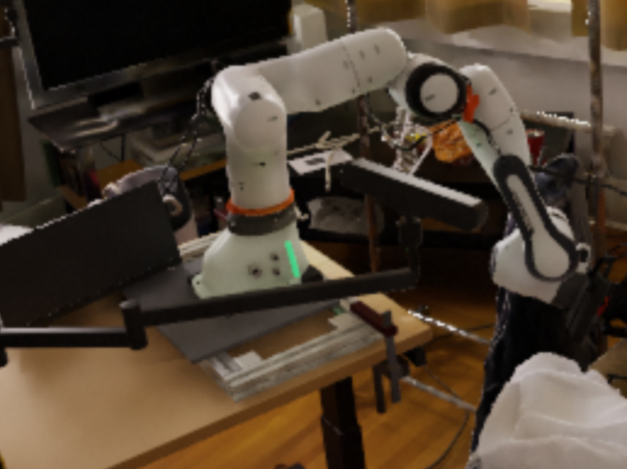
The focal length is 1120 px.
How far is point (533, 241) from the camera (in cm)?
205.7
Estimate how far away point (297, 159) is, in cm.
348.4
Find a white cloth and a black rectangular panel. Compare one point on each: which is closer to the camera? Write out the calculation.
White cloth: at (599, 443), depth ≈ 169.2 cm
Black rectangular panel: at (61, 249), depth ≈ 208.5 cm
Comparison: 169.2 < 208.5
Closer to the camera: white cloth
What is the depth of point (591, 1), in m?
2.244
